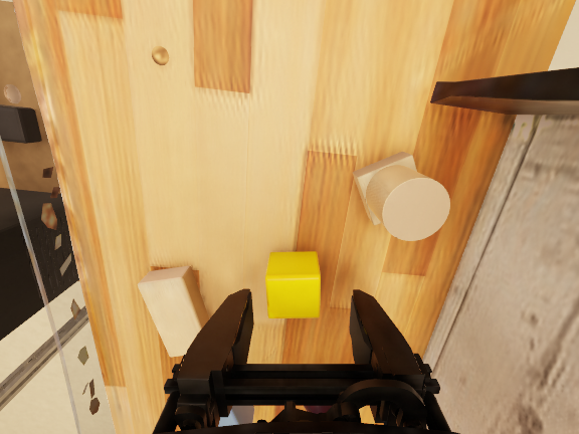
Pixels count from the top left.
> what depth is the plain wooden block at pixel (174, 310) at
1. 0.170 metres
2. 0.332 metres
1
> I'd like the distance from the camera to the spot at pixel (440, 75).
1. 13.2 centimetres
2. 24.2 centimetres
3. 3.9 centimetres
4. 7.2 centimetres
1
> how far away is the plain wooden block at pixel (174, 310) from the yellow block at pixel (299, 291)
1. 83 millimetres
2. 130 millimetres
1
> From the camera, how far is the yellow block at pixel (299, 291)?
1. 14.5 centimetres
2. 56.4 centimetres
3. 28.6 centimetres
1
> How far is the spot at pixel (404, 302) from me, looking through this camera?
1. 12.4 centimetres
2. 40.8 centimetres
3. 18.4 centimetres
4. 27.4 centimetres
3
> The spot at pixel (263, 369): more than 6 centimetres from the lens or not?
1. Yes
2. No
1
